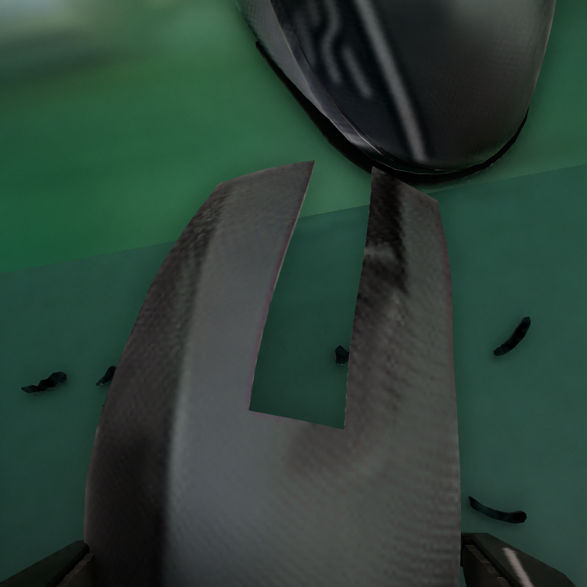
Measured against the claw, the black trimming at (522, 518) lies right.
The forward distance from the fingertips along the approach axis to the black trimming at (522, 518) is 3 centimeters.
